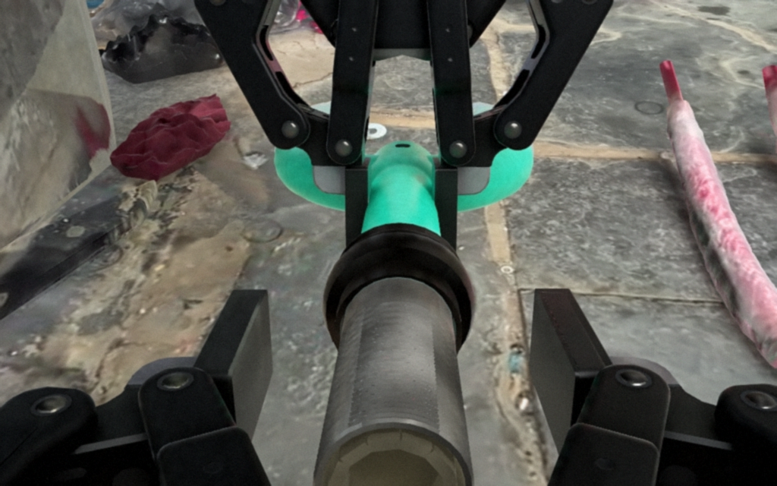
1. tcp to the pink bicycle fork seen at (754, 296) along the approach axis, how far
Approx. 22.5cm
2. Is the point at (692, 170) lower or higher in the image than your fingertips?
Higher
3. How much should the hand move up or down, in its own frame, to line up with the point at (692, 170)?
Down 5.7cm
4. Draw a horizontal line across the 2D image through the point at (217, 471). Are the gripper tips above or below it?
Above
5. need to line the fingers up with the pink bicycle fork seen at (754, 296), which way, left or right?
Right
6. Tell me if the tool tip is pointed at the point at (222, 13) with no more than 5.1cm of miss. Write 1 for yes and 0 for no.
0
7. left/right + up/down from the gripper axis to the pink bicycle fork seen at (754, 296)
Right 21.9cm, down 10.1cm
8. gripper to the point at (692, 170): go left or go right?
Right
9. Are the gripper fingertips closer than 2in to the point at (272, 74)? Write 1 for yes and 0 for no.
0
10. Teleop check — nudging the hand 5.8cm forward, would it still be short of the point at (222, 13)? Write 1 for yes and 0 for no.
1
